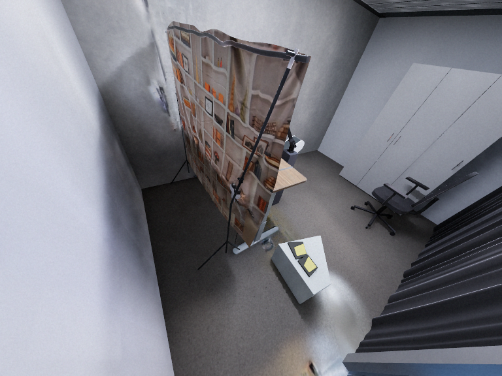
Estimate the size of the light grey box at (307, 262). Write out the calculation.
Physical size ≈ 48.2 cm
Opposite edges: (283, 278), (324, 252)
Size in the image = √((324 - 283)² + (278 - 252)²) = 49 px
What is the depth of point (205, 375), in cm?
104.2
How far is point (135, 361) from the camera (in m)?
0.58
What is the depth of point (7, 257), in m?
0.26
